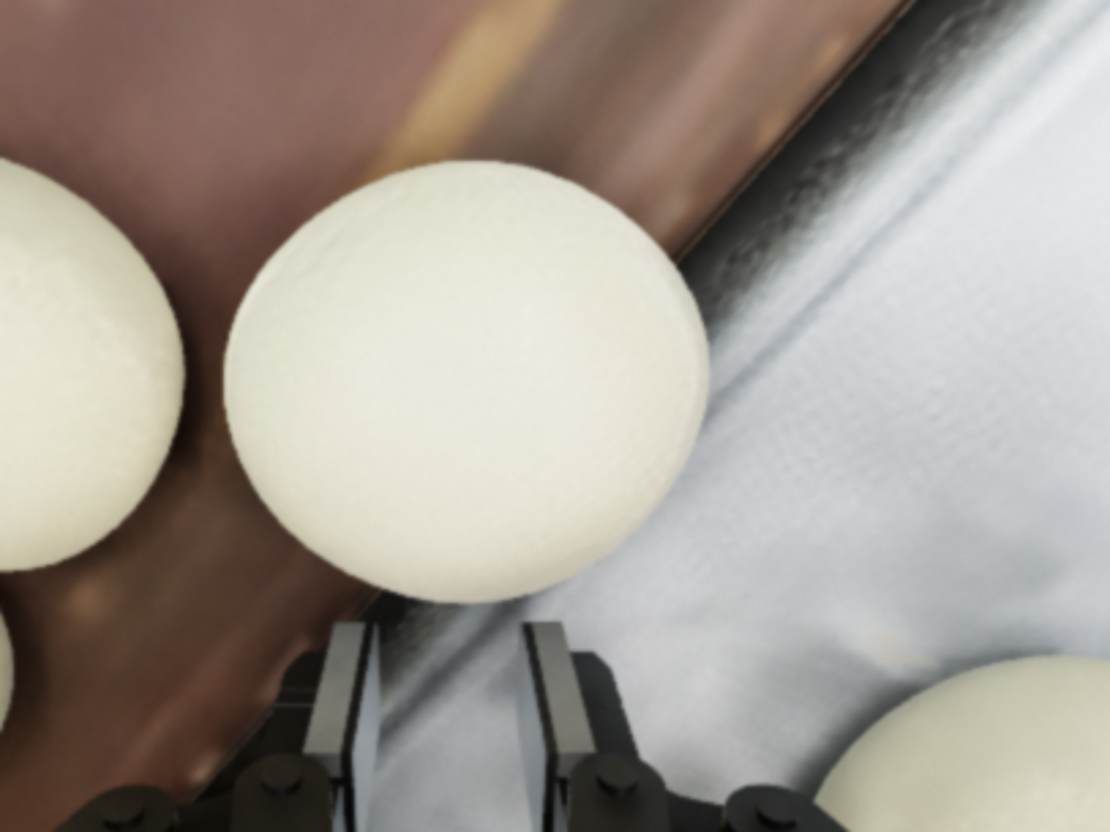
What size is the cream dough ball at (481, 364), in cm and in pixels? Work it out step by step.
Actual size: about 6.0 cm
Endpoints: (304, 542), (628, 218)
Apparent size = sqrt((628 - 304)^2 + (542 - 218)^2) = 458 px
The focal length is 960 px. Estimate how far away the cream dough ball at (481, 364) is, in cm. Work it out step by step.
Depth = focal length * actual size / apparent size = 960 * 6.0 / 458 = 12.6 cm
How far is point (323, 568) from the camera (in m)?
0.17
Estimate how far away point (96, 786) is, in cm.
18.9
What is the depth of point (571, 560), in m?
0.14
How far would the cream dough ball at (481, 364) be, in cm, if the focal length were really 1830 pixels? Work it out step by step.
Depth = focal length * actual size / apparent size = 1830 * 6.0 / 458 = 24.0 cm
